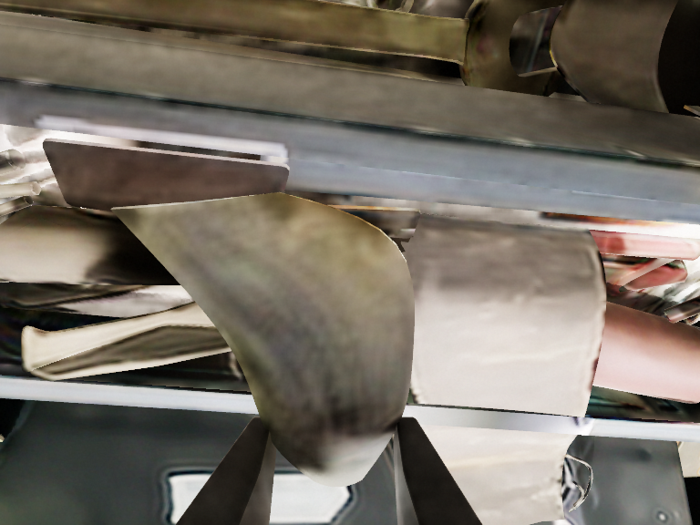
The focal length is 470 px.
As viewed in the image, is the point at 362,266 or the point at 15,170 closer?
the point at 362,266

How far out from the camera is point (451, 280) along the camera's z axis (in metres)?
0.129

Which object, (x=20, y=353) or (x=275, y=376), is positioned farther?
(x=20, y=353)

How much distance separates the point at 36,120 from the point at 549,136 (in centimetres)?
11.1

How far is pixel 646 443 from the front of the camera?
0.630 feet

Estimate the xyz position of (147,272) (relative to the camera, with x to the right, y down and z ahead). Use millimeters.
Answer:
(-57, 3, 131)

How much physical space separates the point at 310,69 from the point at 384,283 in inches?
3.21

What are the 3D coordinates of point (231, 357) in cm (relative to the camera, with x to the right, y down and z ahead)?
(-4.2, 3.4, 16.5)

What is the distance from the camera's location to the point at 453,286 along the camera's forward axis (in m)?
0.129

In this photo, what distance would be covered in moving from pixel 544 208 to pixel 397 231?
3.5 centimetres

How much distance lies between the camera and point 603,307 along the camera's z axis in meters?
0.132

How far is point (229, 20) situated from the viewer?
0.553 feet

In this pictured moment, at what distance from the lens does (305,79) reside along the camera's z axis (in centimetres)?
12.0

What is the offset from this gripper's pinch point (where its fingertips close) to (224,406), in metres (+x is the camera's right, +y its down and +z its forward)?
(-0.035, 0.009, 0.046)

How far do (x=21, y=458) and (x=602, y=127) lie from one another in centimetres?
21.3

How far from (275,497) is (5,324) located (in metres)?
0.114

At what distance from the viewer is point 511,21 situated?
0.189 meters

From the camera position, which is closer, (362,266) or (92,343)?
(362,266)

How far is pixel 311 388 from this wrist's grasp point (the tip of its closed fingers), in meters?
0.021

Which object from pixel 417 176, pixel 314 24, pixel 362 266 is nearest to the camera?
pixel 362 266

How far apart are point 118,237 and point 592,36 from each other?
6.56 inches

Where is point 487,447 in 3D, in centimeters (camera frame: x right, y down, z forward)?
(5.0, 6.7, 17.0)

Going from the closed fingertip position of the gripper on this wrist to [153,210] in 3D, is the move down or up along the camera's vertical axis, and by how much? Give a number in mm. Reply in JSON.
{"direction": "up", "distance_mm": 44}

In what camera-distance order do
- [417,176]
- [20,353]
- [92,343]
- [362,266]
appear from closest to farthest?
[362,266], [417,176], [92,343], [20,353]

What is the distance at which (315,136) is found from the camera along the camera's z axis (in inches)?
3.89

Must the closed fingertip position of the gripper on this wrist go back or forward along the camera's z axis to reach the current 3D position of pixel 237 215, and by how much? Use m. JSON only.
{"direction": "back", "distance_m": 0.031}

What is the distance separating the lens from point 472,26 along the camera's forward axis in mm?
187
